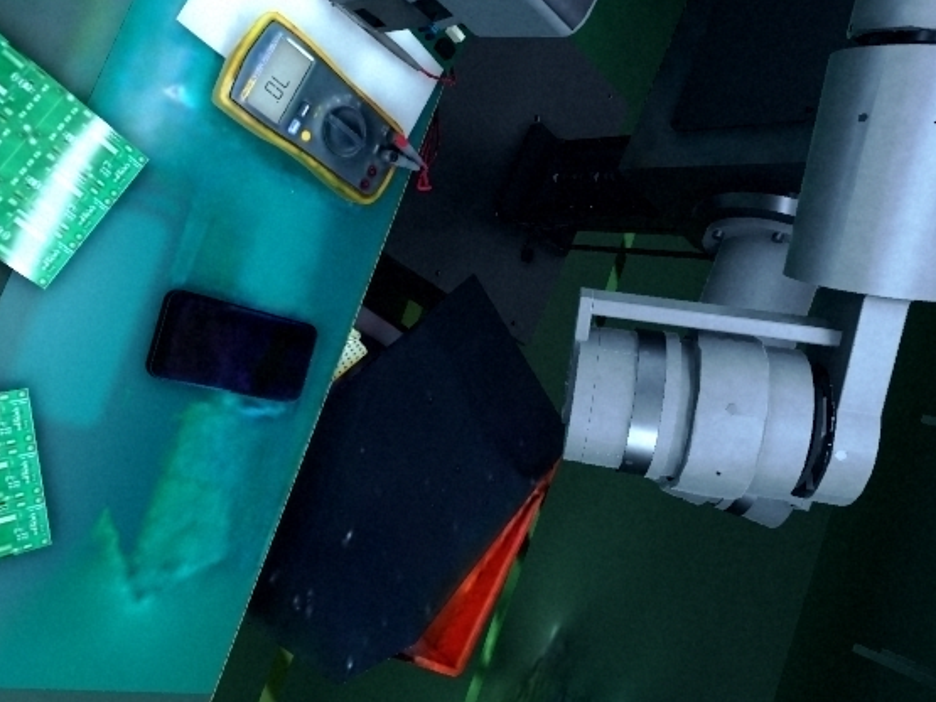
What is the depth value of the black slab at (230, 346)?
Approx. 65.3 cm

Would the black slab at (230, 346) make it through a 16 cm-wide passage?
Yes

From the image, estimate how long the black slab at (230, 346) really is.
Approx. 14.8 cm

